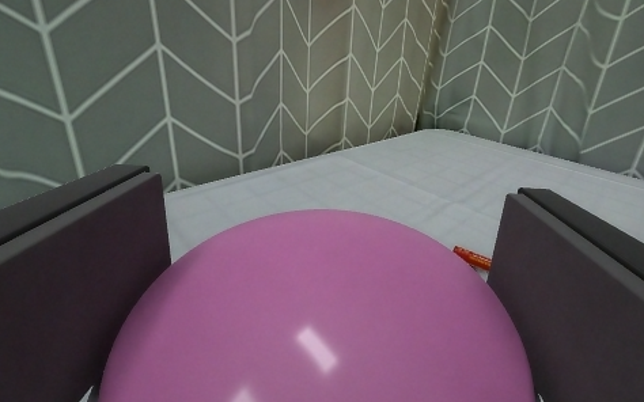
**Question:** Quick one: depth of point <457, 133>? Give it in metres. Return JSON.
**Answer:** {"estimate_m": 0.598}

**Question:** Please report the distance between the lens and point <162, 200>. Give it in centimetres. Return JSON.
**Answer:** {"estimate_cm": 6.6}

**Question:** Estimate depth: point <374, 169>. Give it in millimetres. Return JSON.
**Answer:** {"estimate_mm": 416}

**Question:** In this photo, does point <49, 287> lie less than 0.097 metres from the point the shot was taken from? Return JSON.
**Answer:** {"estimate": true}

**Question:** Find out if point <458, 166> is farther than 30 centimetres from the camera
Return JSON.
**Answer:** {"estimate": true}

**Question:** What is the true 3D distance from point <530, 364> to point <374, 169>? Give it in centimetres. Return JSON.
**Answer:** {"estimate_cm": 37.3}

